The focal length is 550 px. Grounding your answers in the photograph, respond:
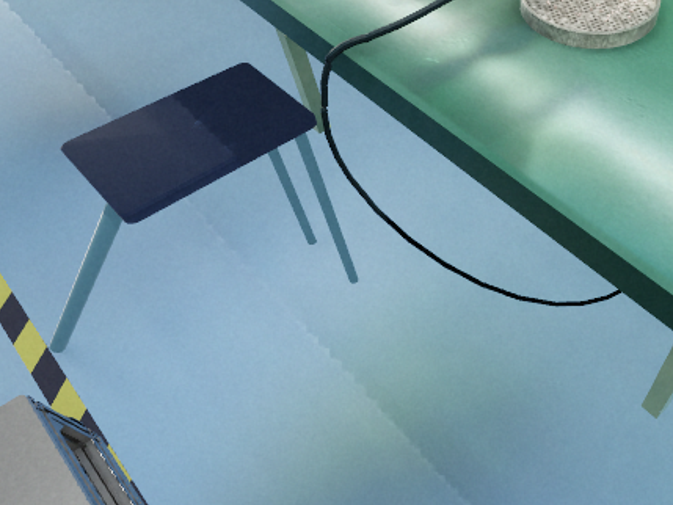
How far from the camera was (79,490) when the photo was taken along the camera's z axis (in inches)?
33.00

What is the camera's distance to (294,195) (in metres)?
1.334

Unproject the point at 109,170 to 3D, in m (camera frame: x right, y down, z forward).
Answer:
(-0.300, -0.108, 1.013)

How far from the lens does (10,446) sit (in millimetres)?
911

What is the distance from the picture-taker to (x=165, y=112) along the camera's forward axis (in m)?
1.086

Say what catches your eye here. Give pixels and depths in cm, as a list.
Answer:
- stool [240, 130]: 101.9 cm
- round gray perforated disc [582, 33]: 43.3 cm

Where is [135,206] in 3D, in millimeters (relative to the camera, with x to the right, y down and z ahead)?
(-252, -53, 949)

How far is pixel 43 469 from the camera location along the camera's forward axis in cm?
87.3

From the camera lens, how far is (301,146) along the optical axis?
1.055 m

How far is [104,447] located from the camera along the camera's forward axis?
1.057m

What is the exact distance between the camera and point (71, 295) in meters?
1.245
